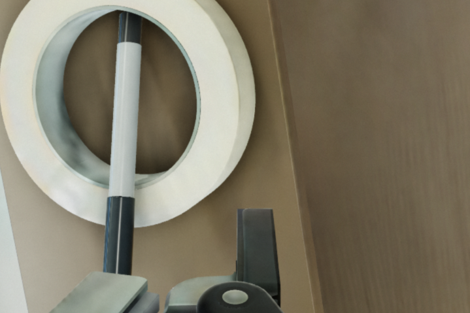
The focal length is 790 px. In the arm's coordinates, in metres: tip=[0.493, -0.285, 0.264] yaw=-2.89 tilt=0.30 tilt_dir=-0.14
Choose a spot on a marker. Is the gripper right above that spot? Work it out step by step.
Marker: at (123, 130)
Spot straight below the gripper: (437, 86)
Error right in the picture ≈ -0.124 m
Error up in the picture ≈ -0.006 m
Picture right, in the arm's axes = (cos(yaw), sin(yaw)) = (cos(-2.89), sin(-2.89)) = (-0.969, -0.249)
Picture up, in the arm's axes = (-sin(yaw), cos(yaw)) = (0.249, -0.969)
Move = error right × picture right + error up × picture up = -0.124 × (-0.969, -0.249) + (-0.006) × (0.249, -0.969) = (0.119, 0.037) m
New position = tip + move = (0.493, -0.285) + (0.119, 0.037) = (0.612, -0.248) m
Distance to move = √(0.119² + 0.037²) = 0.125 m
Lined up (within 0.02 m)? 0.125 ≥ 0.02, so no
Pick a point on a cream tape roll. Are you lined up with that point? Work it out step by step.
Cream tape roll: at (226, 74)
Spot straight below the gripper: (437, 86)
Error right in the picture ≈ -0.079 m
Error up in the picture ≈ 0.019 m
Picture right, in the arm's axes = (cos(yaw), sin(yaw)) = (cos(-2.89), sin(-2.89)) = (-0.969, -0.249)
Picture up, in the arm's axes = (-sin(yaw), cos(yaw)) = (0.249, -0.969)
Move = error right × picture right + error up × picture up = -0.079 × (-0.969, -0.249) + 0.019 × (0.249, -0.969) = (0.081, 0.001) m
New position = tip + move = (0.493, -0.285) + (0.081, 0.001) = (0.574, -0.284) m
Distance to move = √(0.081² + 0.001²) = 0.081 m
Lined up (within 0.02 m)? 0.081 ≥ 0.02, so no
